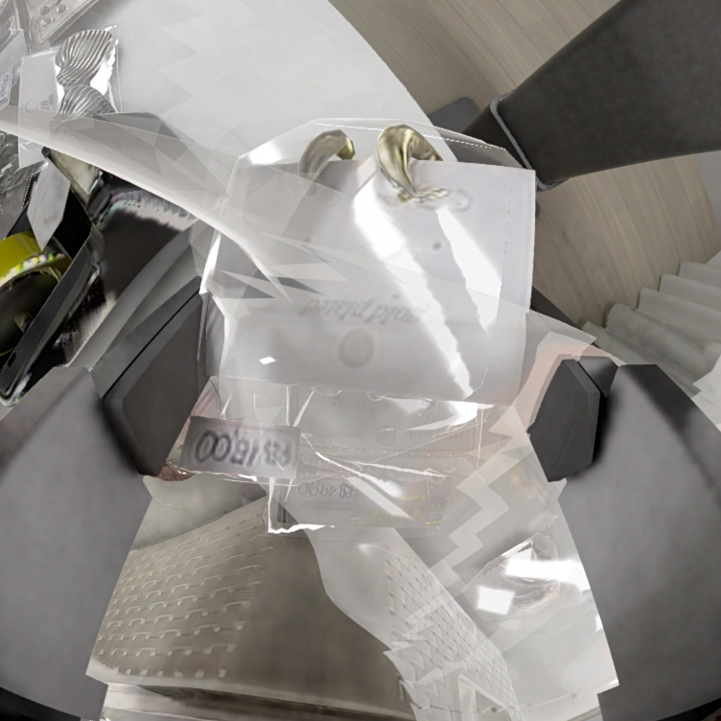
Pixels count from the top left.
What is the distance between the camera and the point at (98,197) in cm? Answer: approx. 7.2 cm
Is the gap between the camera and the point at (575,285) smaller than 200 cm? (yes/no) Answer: yes
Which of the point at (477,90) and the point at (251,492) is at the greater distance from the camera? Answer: the point at (477,90)
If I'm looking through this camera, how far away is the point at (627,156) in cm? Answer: approx. 26.8 cm
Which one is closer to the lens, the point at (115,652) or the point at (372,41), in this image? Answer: the point at (115,652)
